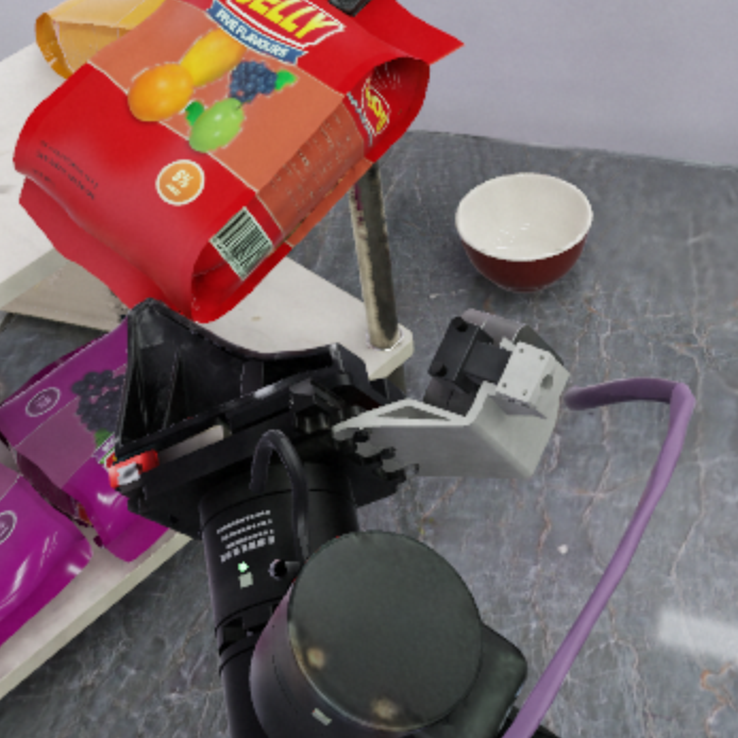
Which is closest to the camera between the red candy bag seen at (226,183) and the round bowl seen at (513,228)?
red candy bag
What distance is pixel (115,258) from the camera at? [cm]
55.5
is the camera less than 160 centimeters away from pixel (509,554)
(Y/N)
Y
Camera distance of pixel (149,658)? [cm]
92.5
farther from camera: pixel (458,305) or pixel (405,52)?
pixel (458,305)
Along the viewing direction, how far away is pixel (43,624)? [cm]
87.3
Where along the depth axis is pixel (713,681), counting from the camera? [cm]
87.4
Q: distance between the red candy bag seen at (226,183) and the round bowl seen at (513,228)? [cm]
68.8
